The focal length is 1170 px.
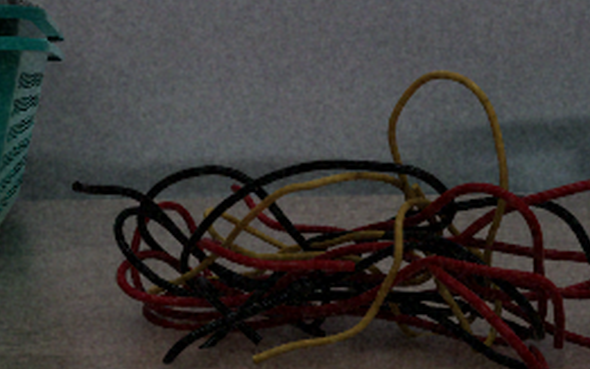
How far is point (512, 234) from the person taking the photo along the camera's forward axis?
66.5cm

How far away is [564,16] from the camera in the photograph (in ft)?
3.272

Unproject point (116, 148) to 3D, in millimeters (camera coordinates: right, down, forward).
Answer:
(-148, -30, 964)

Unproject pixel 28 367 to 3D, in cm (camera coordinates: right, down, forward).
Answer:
(-8.3, 5.7, 36.1)

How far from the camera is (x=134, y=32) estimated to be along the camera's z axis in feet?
3.139

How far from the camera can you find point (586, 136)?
1009 mm

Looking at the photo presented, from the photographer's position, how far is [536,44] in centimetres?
99.7

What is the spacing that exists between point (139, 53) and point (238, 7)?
0.295 ft

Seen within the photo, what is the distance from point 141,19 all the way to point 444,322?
25.01 inches

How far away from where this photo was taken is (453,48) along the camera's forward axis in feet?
3.244

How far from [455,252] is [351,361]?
0.048 metres

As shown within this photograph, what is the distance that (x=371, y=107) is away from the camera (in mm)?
985

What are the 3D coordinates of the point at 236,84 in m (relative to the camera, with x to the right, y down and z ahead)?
(-0.049, -0.083, 0.970)

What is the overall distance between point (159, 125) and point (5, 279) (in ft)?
1.500

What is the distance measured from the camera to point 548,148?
3.301 ft

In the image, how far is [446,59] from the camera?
38.93 inches
